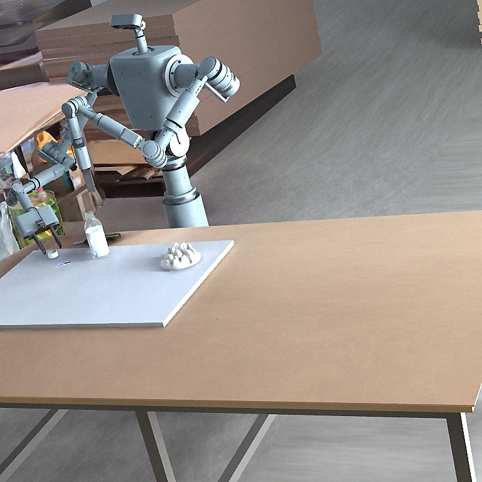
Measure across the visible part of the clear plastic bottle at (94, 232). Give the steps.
Actual size ≈ 18.8 cm
Edge pixels: (88, 211), (102, 258)
Size in pixels = √((102 − 88)² + (258 − 211)²) = 49 px
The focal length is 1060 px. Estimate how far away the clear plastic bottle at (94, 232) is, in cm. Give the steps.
Depth = focal length × actual size / size in pixels = 1060 × 18.8 / 49 = 406.7 cm
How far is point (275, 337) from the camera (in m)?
3.202
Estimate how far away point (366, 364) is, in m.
2.934
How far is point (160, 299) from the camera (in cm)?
360.1
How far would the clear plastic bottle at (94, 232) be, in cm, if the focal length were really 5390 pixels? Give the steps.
Depth = focal length × actual size / size in pixels = 5390 × 18.8 / 49 = 2068.0 cm
